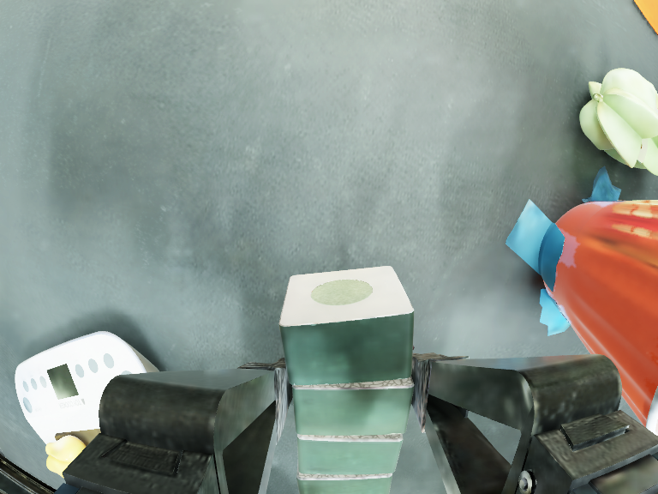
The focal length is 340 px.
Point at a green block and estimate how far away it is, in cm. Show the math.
Position in the image: (363, 315)
Edges: (280, 332), (413, 320)
Size in the image = √((413 - 280)² + (332 - 320)²) = 134 px
Real size ≈ 3.6 cm
Distance from the camera = focal length × real size / size in the image = 340 × 3.6 / 134 = 9.1 cm
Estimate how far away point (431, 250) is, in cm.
16.1
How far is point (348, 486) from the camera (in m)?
0.108
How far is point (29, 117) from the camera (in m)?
0.138
